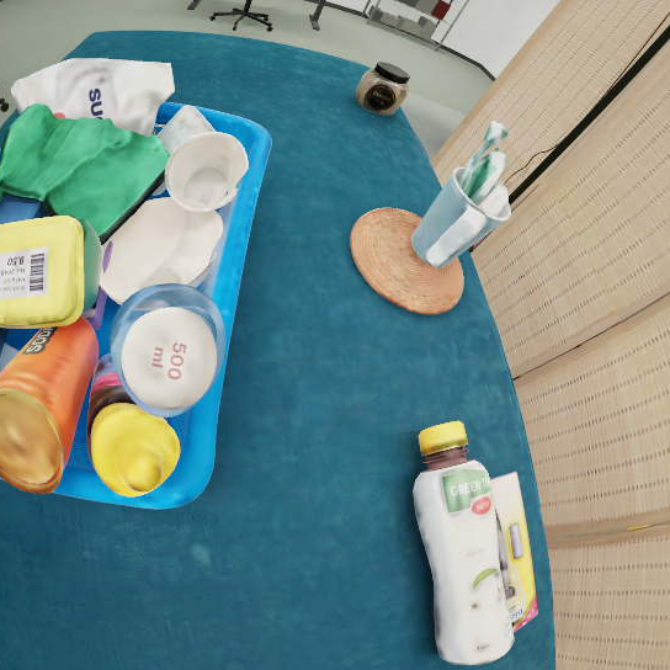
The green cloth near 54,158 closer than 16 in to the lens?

Yes

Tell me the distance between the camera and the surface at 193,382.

4.2 in

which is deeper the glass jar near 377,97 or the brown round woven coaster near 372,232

The glass jar

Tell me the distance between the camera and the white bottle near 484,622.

7.6 in

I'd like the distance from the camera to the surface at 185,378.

4.2 in

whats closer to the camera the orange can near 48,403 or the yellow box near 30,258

The orange can

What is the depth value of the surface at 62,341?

6.7 in

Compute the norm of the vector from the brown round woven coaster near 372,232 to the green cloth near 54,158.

13.7 in

